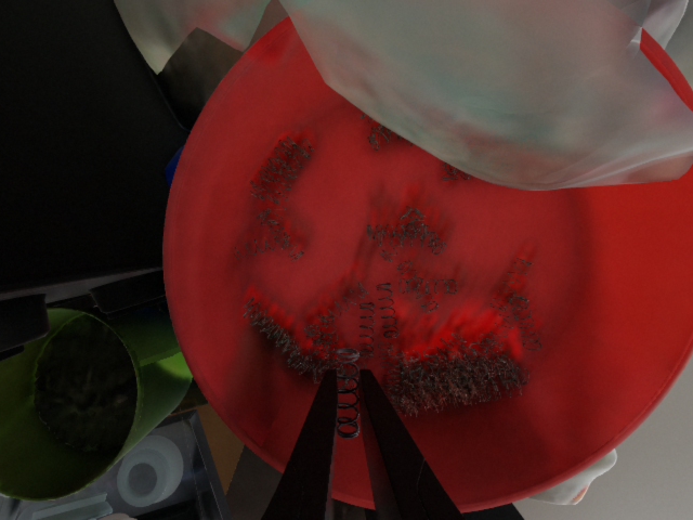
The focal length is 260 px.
Q1. nearer the camera? the spring near (341,403) or the clear rubber ring near (169,464)
A1. The spring

Q2. I want to know how far the spot at pixel (482,195) is from the camera. (Unit: centimeters)
A2. ~14.8 centimetres

Q3. Estimate the camera's range to the spot at pixel (222,237). (Unit: centimeters)
A3. ~12.5 centimetres

Q4. How far off is the spring near (341,403) from the clear rubber ring near (169,464), in centimeters?
A4. ~19.8 centimetres

